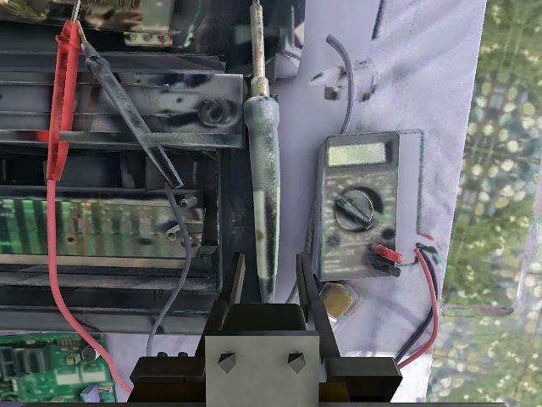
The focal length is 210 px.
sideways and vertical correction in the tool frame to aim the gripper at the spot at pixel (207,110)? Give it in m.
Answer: left: 0.044 meters, then up: 0.097 meters
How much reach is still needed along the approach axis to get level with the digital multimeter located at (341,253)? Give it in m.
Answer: about 0.035 meters
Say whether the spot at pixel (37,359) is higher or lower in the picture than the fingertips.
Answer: lower
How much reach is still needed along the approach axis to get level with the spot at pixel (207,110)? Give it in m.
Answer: about 0.045 meters
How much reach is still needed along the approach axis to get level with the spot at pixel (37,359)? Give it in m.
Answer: about 0.010 meters
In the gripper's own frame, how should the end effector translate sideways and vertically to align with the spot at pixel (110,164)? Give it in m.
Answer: left: 0.151 meters, then up: 0.049 meters
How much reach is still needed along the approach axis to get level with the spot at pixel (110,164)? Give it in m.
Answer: about 0.076 meters
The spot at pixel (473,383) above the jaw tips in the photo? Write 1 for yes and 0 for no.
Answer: 0
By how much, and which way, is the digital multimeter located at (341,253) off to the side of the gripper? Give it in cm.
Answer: right: 6.5 centimeters
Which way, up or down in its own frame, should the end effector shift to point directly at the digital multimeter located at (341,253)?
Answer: down
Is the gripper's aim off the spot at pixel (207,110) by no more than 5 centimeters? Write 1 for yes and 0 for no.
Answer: 0
